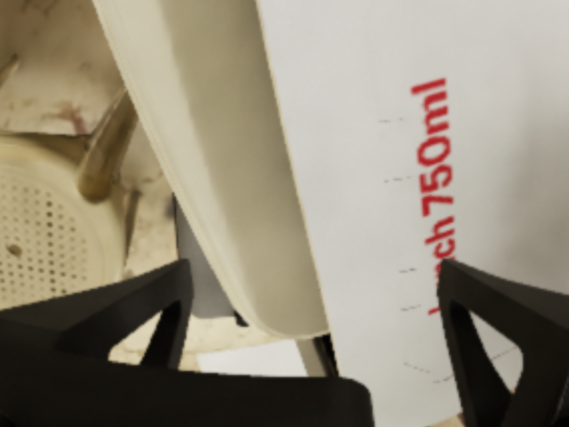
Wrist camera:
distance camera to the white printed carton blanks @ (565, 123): 8.2 inches
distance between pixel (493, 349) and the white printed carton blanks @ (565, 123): 6.6 inches
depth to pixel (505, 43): 6.9 inches
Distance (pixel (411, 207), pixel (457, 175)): 1.0 inches
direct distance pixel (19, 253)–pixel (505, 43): 23.2 inches
